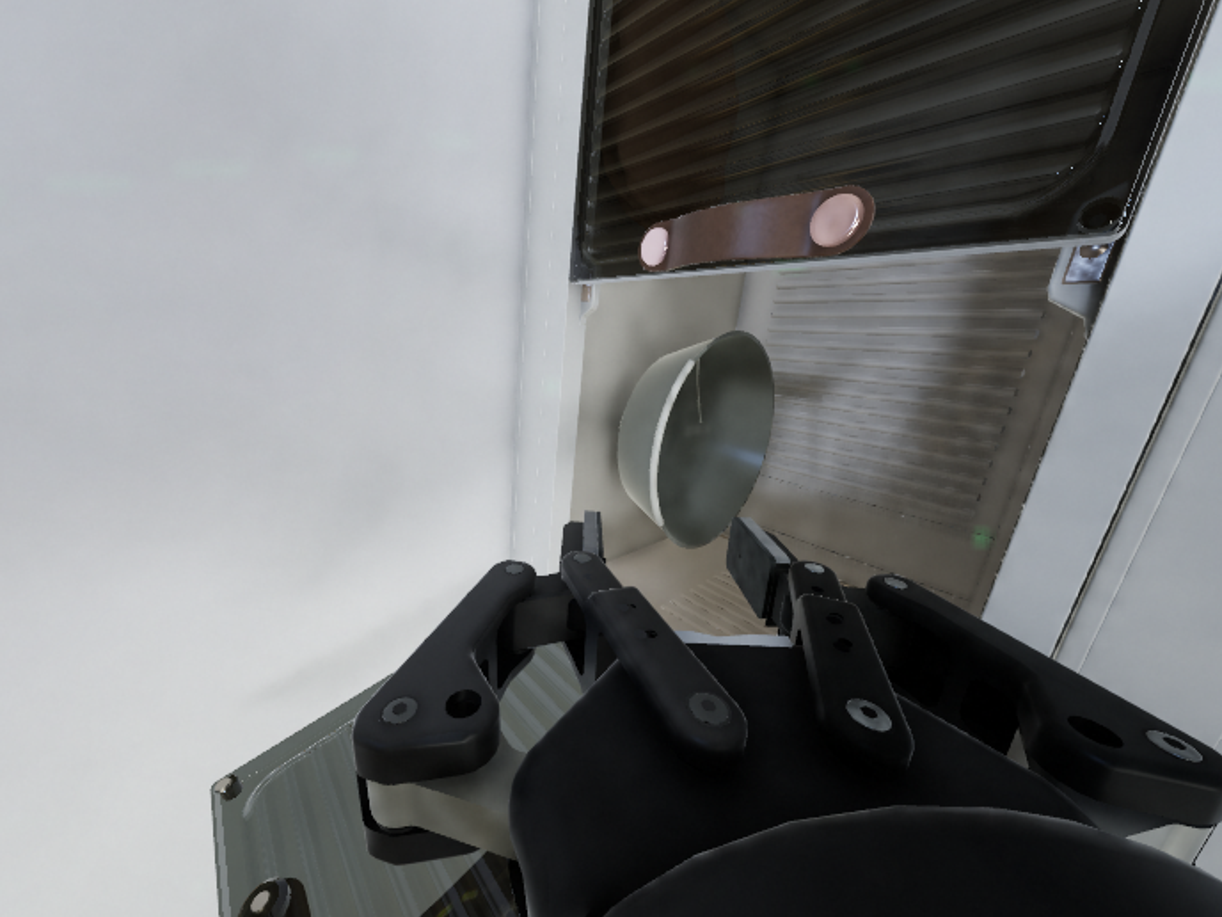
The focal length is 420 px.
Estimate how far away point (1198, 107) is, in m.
0.091
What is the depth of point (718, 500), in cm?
39.7
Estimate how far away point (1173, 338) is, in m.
0.097
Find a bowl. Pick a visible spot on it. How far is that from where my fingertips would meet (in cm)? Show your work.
Where the fingertips would meet: at (664, 536), depth: about 16.7 cm
Bowl: at (690, 422), depth: about 41.2 cm
Forward = object depth - fingertip depth = 41.2 - 16.7 = 24.5 cm
Right of the fingertips: about 7.8 cm
Down from the fingertips: about -7.0 cm
Straight-line distance = sqrt(forward^2 + right^2 + down^2) = sqrt(24.5^2 + 7.8^2 + (-7.0)^2) = 26.6 cm
